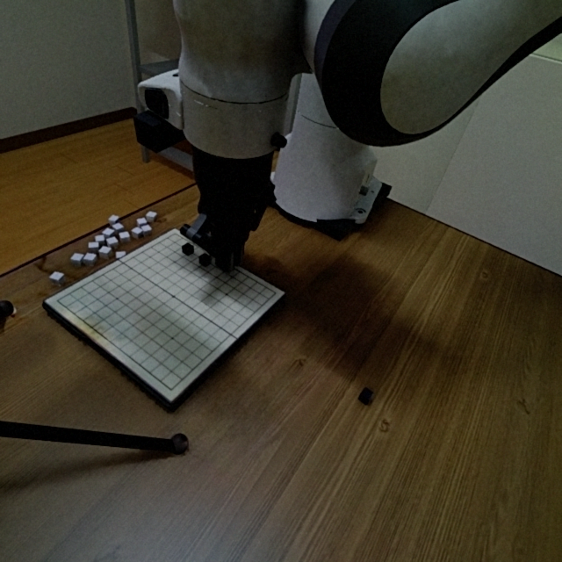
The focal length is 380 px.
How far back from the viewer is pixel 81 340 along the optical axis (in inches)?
15.26

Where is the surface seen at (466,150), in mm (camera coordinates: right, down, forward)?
(567, -398, 1149)

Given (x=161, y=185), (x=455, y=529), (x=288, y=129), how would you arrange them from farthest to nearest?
(x=161, y=185) > (x=288, y=129) > (x=455, y=529)

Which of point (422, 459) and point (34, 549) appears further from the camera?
point (422, 459)

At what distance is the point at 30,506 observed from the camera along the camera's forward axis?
278 mm

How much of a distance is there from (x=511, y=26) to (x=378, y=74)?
0.074 m

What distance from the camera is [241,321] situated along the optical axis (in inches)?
16.35

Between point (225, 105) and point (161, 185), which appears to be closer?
point (225, 105)

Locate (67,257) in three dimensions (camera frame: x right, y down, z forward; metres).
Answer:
(-0.267, -0.029, 0.471)

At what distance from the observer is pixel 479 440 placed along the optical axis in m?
0.370

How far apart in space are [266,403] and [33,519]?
0.197 m

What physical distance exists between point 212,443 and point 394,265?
1.184 ft

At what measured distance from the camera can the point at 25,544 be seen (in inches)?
10.31

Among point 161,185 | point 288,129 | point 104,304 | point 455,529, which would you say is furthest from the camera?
point 161,185

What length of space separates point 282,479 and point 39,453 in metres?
0.199

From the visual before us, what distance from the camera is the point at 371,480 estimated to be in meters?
0.327

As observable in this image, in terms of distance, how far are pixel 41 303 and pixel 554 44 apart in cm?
154.1

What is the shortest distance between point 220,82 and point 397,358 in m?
0.331

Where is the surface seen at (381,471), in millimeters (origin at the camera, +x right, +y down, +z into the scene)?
(89, 169, 334)

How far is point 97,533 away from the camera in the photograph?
0.272m

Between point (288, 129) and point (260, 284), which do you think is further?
point (288, 129)

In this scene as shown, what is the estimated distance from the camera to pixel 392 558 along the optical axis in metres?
0.287

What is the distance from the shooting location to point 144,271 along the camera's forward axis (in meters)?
0.450
